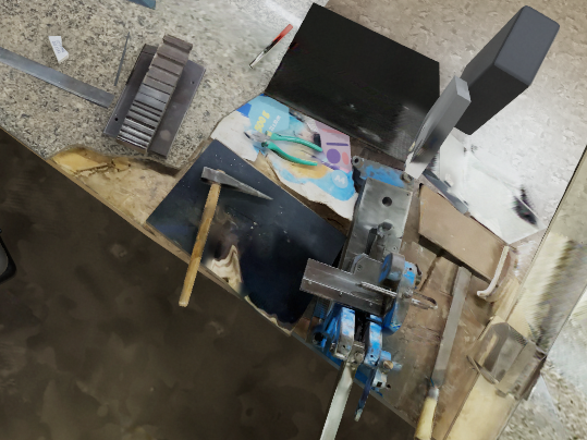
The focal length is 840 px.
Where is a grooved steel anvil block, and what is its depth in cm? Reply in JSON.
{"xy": [149, 122], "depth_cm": 145.5}
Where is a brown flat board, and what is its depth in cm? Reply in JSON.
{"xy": [437, 212], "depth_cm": 154.5}
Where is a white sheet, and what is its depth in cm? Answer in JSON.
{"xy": [486, 195], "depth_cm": 157.5}
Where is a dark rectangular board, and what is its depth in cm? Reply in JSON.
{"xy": [265, 239], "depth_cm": 147.8}
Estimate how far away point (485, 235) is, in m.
1.54
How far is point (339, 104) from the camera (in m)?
1.58
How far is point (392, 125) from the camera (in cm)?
158.6
